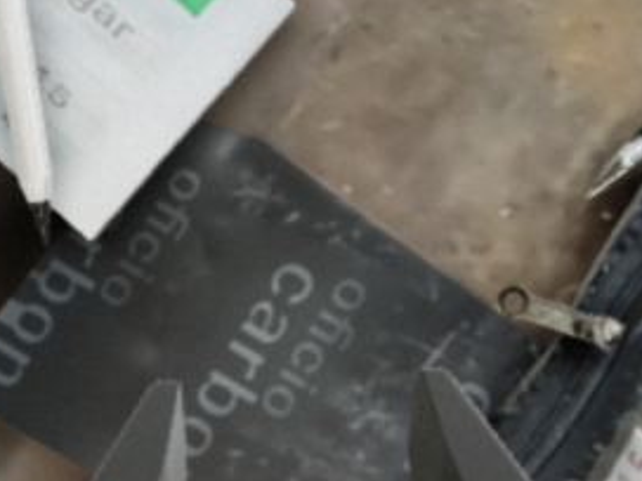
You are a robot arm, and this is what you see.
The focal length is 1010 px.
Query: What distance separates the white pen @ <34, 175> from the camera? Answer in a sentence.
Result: That's 27.8 centimetres.
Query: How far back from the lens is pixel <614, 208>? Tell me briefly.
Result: Somewhere near 31.2 centimetres.
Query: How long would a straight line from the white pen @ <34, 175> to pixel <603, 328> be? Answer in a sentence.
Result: I get 16.1 centimetres.
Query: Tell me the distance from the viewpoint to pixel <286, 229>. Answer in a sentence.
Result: The camera is 30.7 centimetres from pixel <286, 229>.
